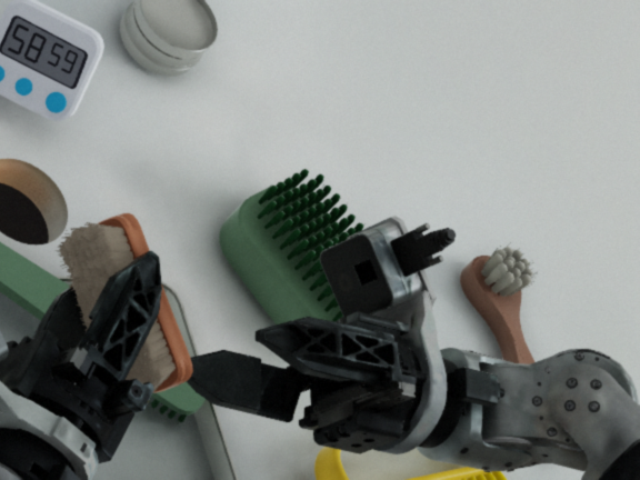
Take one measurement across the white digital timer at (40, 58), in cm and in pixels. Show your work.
Physical size ≈ 5.9 cm
Edges: (18, 104), (63, 14)
Size in the image = sqrt((63 - 18)^2 + (104 - 14)^2) = 101 px
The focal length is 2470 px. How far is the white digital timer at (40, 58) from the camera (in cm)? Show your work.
Distance = focal length * physical size / size in the image = 2470 * 5.9 / 101 = 144.3 cm
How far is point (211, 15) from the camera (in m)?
1.554
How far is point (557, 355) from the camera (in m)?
1.314
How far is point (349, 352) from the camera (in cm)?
123.0
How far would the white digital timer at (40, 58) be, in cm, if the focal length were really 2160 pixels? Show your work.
Distance = focal length * physical size / size in the image = 2160 * 5.9 / 101 = 126.2 cm
